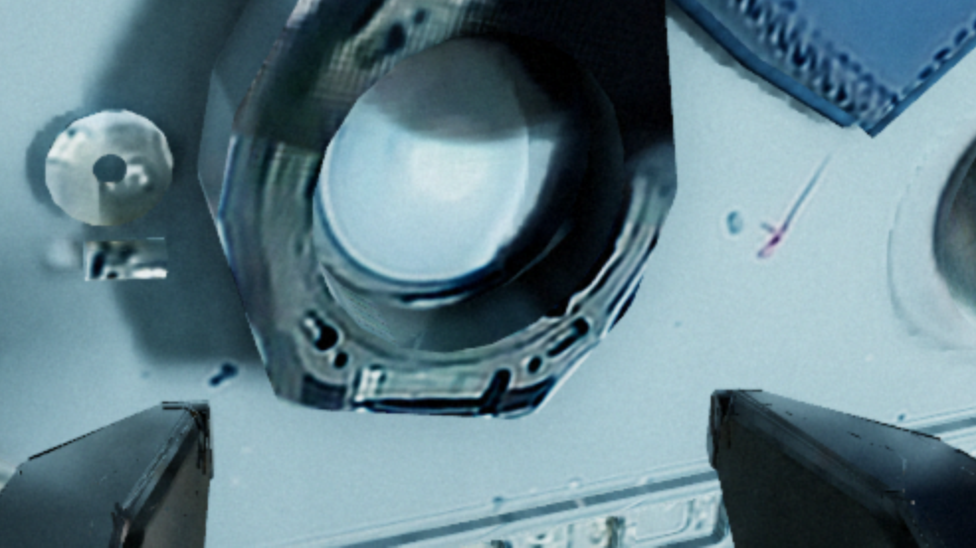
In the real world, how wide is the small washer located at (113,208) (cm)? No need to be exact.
1

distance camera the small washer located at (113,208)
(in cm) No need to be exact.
13

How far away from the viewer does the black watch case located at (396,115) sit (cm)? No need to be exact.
13

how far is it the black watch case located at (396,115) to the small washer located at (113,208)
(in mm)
26

